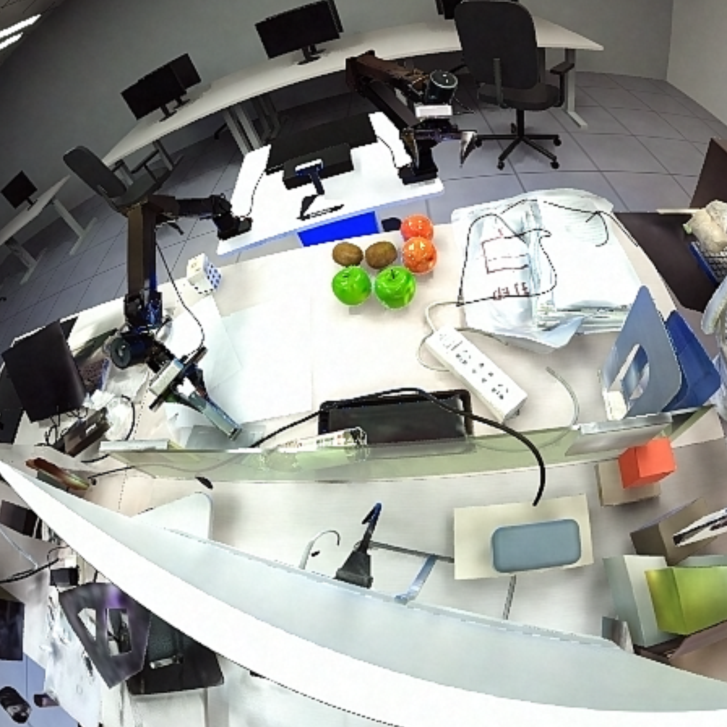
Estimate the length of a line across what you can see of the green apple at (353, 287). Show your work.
Physical size ≈ 8.3 cm
Opposite edges: (341, 269), (363, 302)
Size in the image = √((363 − 341)² + (302 − 269)²) = 40 px
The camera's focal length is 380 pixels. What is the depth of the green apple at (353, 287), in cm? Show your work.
Distance from the camera = focal length × physical size / size in the image = 380 × 8.3 / 40 = 78.9 cm
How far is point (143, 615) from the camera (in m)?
0.412
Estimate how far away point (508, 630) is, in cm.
27.4
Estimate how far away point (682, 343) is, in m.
0.400
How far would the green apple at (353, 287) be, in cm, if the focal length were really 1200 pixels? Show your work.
Distance from the camera = focal length × physical size / size in the image = 1200 × 8.3 / 40 = 249.0 cm
